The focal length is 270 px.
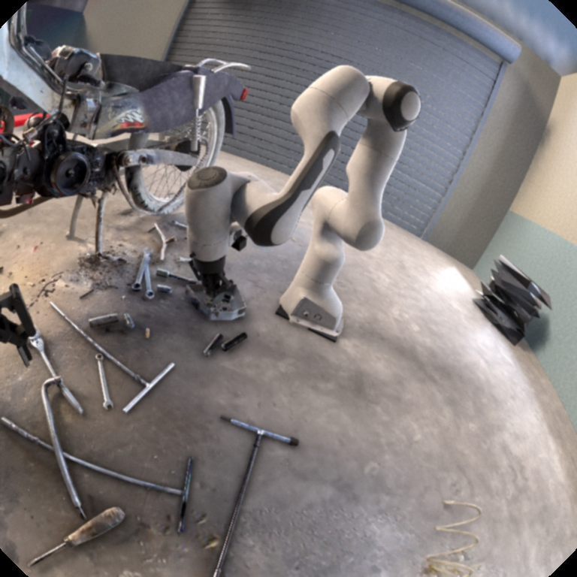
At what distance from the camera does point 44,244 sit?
2.043 feet

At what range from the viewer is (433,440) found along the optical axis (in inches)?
22.85

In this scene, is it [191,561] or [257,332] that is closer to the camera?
[191,561]

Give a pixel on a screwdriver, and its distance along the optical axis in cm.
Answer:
(104,521), 21.1 cm

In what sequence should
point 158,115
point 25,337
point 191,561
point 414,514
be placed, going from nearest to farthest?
point 25,337 → point 191,561 → point 414,514 → point 158,115

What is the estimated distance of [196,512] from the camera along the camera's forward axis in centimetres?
30.5

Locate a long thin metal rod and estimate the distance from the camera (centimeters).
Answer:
[188, 469], 35.6 centimeters

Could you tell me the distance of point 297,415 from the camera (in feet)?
1.776

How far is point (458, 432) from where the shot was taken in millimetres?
627

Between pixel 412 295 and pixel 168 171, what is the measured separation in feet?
5.761

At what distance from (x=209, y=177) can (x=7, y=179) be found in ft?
1.585

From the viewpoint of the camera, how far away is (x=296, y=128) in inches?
17.76

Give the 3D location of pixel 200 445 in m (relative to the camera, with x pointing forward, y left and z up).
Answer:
(0.408, 0.160, -0.285)

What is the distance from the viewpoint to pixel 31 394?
0.313 metres

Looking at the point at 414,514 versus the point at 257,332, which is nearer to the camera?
the point at 414,514

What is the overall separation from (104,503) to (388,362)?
2.716ft

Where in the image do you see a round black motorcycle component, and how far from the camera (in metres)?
(67, 179), 0.455 metres

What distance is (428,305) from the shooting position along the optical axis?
1.323 metres

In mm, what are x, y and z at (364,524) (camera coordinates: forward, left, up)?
(359, -145, -452)

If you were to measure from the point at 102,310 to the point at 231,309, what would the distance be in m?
0.347
